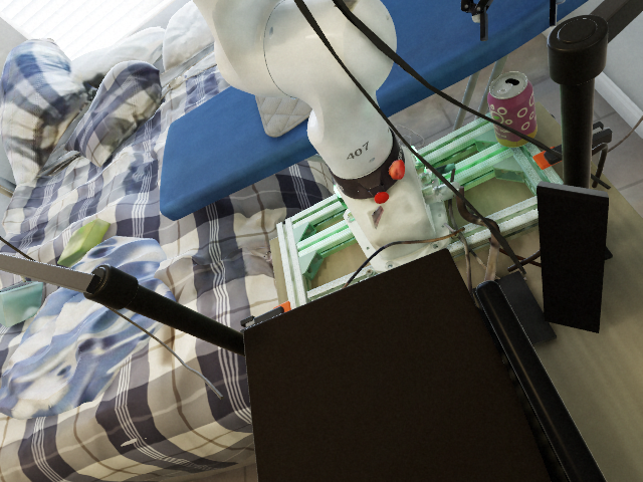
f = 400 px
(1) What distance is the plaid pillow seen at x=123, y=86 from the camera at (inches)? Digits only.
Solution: 69
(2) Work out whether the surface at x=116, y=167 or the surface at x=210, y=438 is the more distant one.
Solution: surface at x=116, y=167
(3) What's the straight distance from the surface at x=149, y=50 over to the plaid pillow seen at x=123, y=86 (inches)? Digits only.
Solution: 8
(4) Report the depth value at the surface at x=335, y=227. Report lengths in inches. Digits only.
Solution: 31
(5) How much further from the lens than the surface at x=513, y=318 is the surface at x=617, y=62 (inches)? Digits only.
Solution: 38
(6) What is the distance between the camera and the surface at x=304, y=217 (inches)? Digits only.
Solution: 34
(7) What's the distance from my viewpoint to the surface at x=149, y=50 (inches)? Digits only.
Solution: 71
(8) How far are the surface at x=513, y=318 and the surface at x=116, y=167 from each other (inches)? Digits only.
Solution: 64
